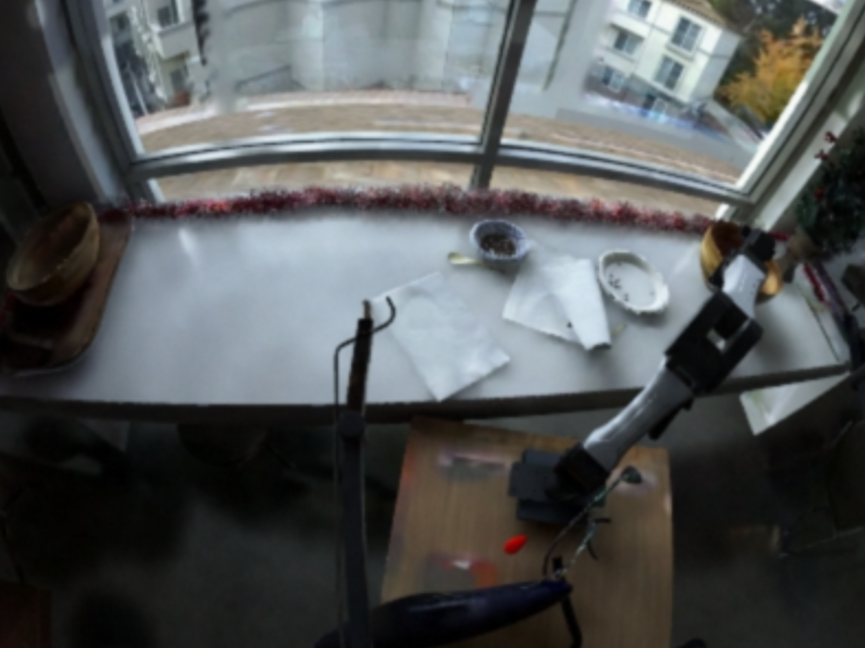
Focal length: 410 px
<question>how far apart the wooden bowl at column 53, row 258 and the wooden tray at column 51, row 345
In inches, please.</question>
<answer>13.9 inches.</answer>
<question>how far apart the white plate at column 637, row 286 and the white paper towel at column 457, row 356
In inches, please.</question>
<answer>21.9 inches.</answer>
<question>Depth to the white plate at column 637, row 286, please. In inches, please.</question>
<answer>40.8 inches.</answer>
